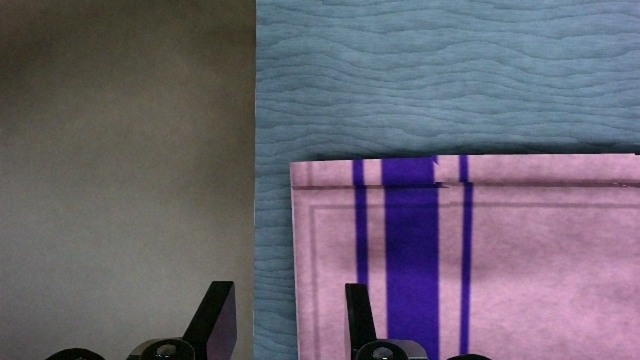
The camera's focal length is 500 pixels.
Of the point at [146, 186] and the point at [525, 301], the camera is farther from the point at [146, 186].
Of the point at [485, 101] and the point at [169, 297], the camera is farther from the point at [169, 297].
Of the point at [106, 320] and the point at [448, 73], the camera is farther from the point at [106, 320].
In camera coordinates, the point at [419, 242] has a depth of 187 millimeters.
